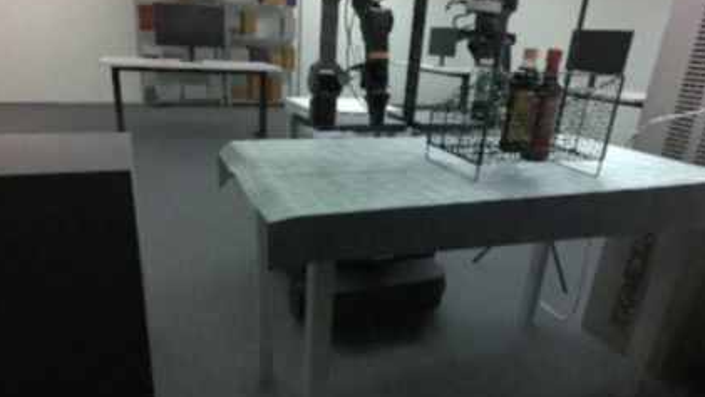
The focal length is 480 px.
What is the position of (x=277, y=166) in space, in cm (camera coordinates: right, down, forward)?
(-17.3, -7.1, 110.0)

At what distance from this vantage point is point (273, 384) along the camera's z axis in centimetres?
148.5

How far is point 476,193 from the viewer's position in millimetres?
993

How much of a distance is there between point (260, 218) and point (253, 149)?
0.660ft

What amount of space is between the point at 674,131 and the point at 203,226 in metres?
2.18

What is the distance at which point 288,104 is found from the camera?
83.72 inches

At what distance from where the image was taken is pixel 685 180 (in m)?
1.22

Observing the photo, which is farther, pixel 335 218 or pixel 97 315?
pixel 97 315

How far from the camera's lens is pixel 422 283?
182.2 cm

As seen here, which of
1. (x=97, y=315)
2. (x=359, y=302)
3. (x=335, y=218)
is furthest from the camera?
(x=359, y=302)

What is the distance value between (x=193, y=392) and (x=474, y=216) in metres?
1.02

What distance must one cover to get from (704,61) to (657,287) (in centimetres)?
69.0

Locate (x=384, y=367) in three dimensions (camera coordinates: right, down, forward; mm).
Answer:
(107, 574, 1605)

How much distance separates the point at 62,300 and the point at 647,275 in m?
1.81

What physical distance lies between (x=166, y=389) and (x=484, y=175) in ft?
3.68

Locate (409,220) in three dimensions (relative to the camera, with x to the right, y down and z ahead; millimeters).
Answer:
(106, 42, 902)

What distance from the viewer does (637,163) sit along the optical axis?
4.553ft

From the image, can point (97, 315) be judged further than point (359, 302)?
No

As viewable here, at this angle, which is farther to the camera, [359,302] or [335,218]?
[359,302]

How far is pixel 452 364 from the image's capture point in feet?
5.42

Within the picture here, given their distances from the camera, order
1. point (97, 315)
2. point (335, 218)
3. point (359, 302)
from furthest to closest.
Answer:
point (359, 302) > point (97, 315) > point (335, 218)

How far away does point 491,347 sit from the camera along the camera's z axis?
69.40 inches

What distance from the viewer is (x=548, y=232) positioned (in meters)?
1.06
